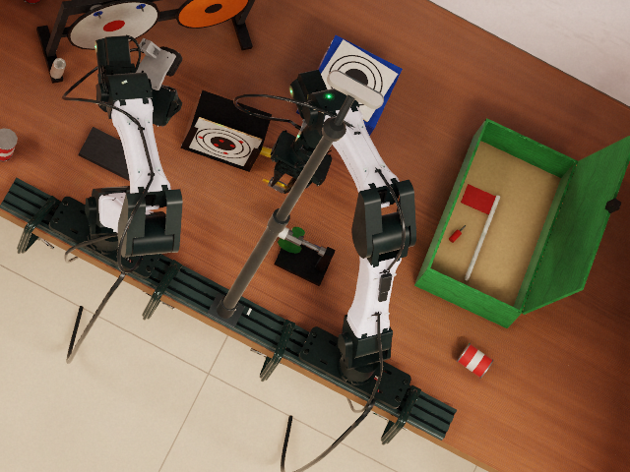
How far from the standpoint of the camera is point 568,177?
464.8cm

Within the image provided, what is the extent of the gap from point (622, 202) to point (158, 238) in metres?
1.093

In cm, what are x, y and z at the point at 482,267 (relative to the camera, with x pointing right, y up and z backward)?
(31.1, -5.9, -461.2)

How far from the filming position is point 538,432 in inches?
177.86

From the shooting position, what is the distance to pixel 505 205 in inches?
184.03

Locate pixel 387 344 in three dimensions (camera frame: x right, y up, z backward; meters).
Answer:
(0.126, -0.189, -4.328)

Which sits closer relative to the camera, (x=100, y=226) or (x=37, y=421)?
(x=100, y=226)

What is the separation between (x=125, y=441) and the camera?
16.872 feet

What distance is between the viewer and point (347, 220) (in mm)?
4585

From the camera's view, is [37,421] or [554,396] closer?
[554,396]

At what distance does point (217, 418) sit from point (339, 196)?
0.803m

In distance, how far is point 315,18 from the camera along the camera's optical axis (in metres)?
4.731

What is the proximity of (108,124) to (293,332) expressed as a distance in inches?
20.22

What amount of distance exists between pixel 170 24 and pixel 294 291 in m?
0.567

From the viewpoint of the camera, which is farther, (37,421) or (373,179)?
(37,421)

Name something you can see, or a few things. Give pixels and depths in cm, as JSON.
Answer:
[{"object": "stand", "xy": [313, 265], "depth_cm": 452.3}, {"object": "blue box", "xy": [375, 119], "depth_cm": 458.3}, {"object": "case", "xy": [539, 193], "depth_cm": 470.2}, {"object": "flag", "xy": [473, 196], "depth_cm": 466.1}]

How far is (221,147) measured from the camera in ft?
14.844

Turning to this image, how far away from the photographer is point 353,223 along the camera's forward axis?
13.587 feet
